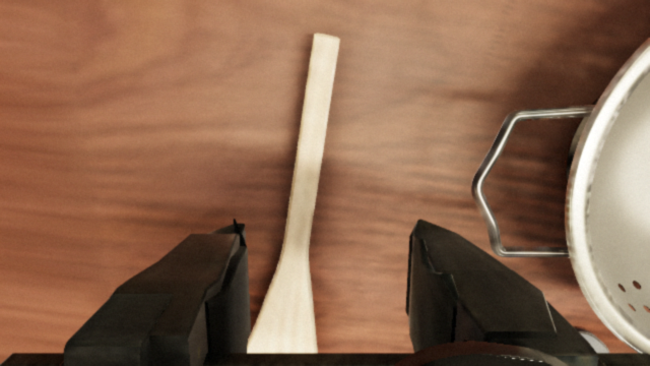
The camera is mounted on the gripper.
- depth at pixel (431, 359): 50 millimetres
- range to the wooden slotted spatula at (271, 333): 146 millimetres
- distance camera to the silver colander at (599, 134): 99 millimetres
